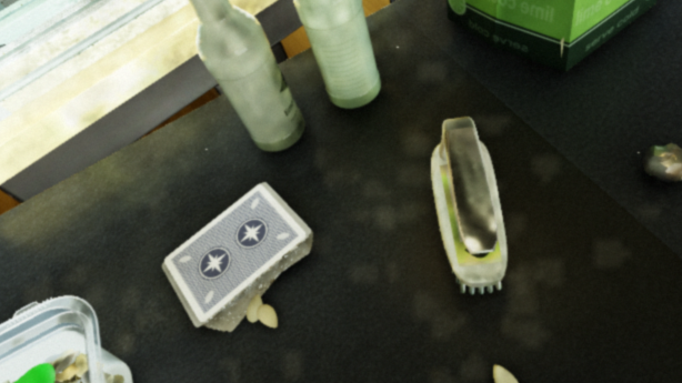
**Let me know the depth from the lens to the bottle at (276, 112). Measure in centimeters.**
33.9 cm.

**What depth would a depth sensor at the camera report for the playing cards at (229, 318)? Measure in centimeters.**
29.8 cm.

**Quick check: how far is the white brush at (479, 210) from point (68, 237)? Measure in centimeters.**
33.6 cm.

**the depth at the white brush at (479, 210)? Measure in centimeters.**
23.1 cm.

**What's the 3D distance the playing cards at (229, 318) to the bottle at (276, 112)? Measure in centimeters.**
15.2 cm.

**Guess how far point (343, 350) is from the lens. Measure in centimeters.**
27.2 cm.

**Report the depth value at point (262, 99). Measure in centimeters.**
32.4 cm.

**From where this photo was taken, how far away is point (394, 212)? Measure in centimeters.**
31.5 cm.

